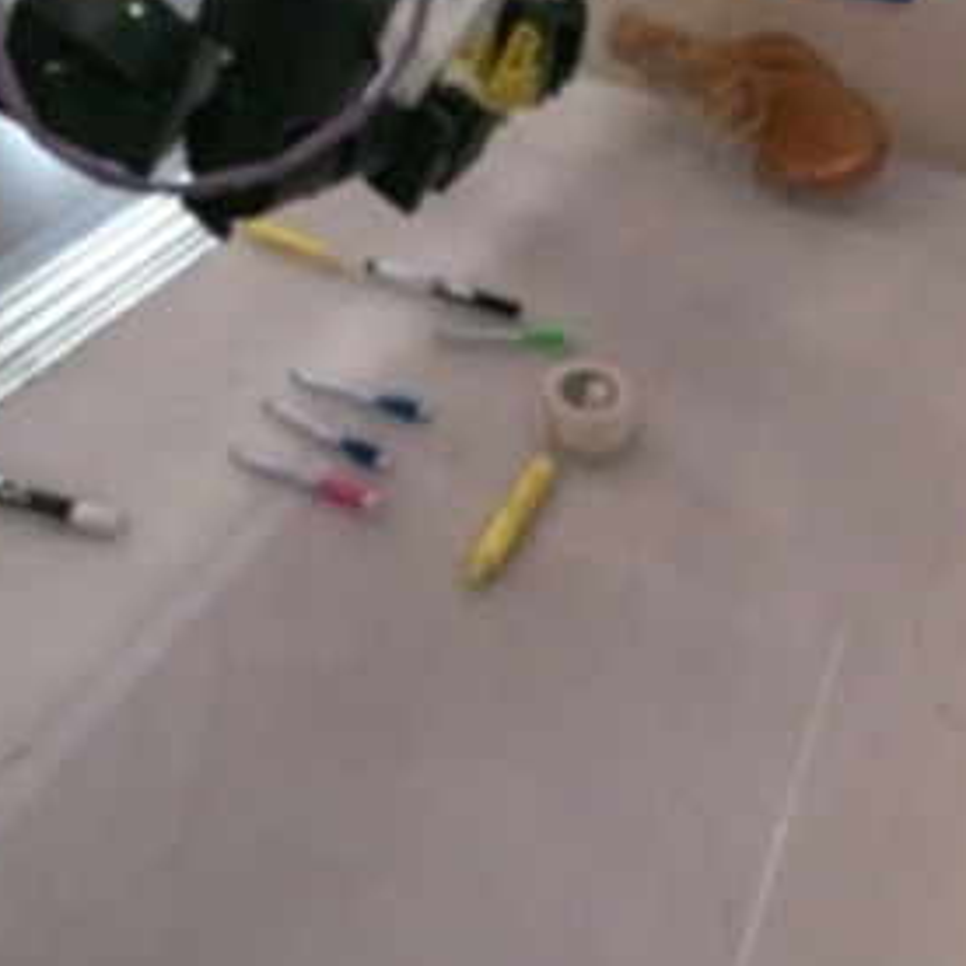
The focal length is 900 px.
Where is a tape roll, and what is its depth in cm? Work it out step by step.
Pixel: (579, 432)
Edges: (578, 461), (592, 361)
Size in the image = sqrt((592 - 578)**2 + (461 - 361)**2) = 101 px
Physical size ~ 7.7 cm
Depth = focal length * physical size / size in the image = 900 * 7.7 / 101 = 68.6 cm
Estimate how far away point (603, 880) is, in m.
0.448
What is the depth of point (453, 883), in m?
0.446
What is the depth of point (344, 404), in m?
0.692
